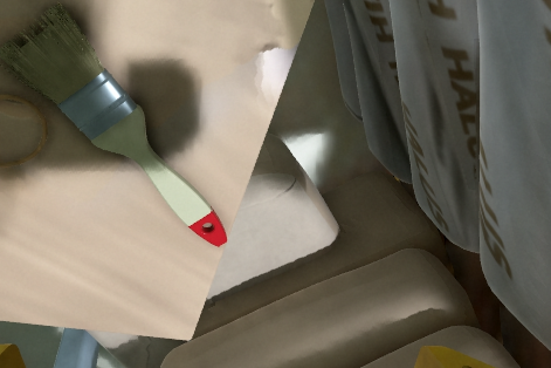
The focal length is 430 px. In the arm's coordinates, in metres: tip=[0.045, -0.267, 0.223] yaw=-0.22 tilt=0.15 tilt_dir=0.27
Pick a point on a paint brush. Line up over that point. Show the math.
Paint brush: pixel (122, 121)
Where the gripper would land: (187, 97)
Gap right in the picture: about -0.042 m
Gap up in the picture: about -0.011 m
Picture right, in the arm's axes = (cos(yaw), sin(yaw)) = (cos(-0.22), sin(-0.22)) = (0.976, -0.218)
Picture up, in the arm's axes = (-sin(yaw), cos(yaw)) = (0.218, 0.976)
Move = gap right * picture right + gap up * picture up = -0.042 * (0.976, -0.218) + (-0.011) * (0.218, 0.976) = (-0.043, -0.002) m
Target = tip + move = (0.045, -0.267) + (-0.043, -0.002) = (0.002, -0.269) m
Length of the move = sqrt((-0.043)^2 + (-0.002)^2) = 0.043 m
Lined up already (within 0.02 m)? 0.043 >= 0.02, so no
